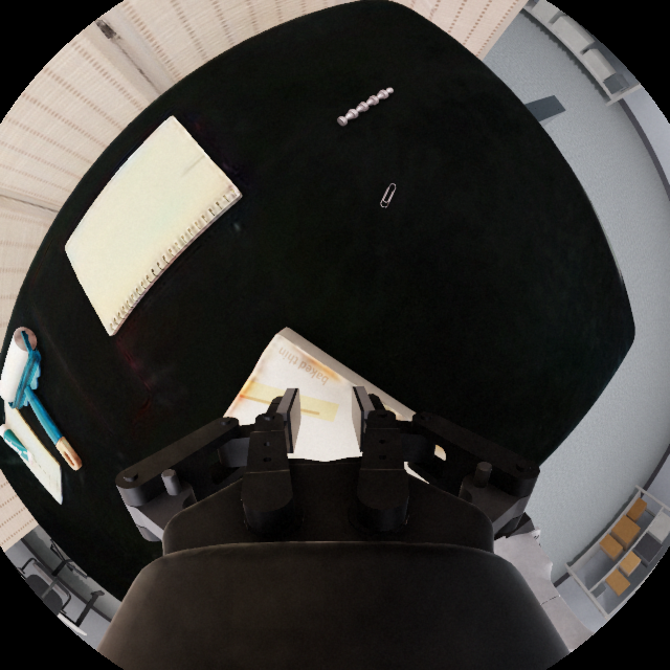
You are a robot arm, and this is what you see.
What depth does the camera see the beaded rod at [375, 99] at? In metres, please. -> 0.204 meters
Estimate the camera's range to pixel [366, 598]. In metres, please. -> 0.016 meters
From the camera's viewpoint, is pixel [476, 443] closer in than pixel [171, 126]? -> yes
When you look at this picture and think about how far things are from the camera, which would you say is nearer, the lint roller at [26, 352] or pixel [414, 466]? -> pixel [414, 466]
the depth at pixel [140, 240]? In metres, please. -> 0.218 meters
